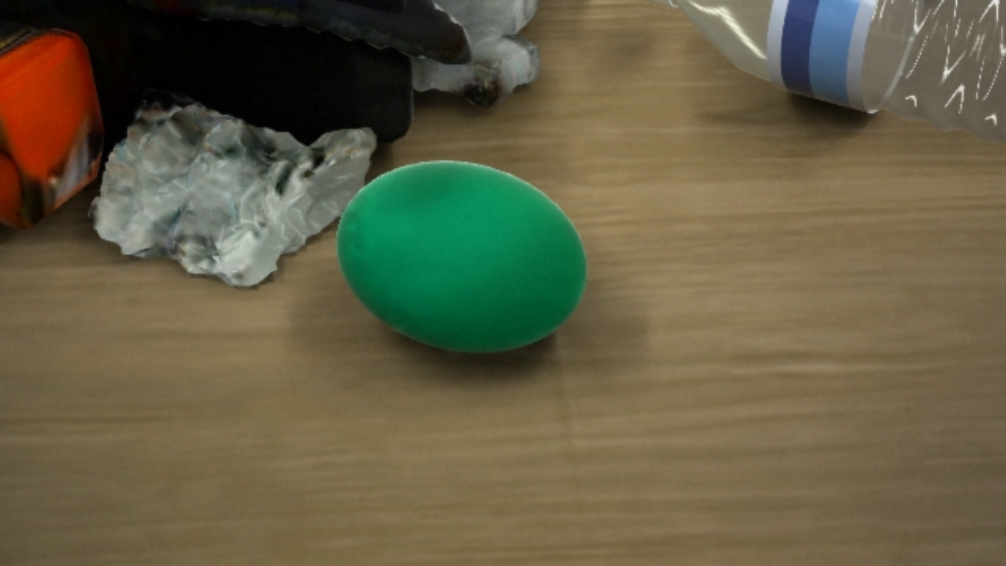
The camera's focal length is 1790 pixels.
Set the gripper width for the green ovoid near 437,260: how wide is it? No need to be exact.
Approximately 3 inches.
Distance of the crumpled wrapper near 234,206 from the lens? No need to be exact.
Approximately 21 inches.
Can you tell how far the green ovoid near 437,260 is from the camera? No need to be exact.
Approximately 19 inches.
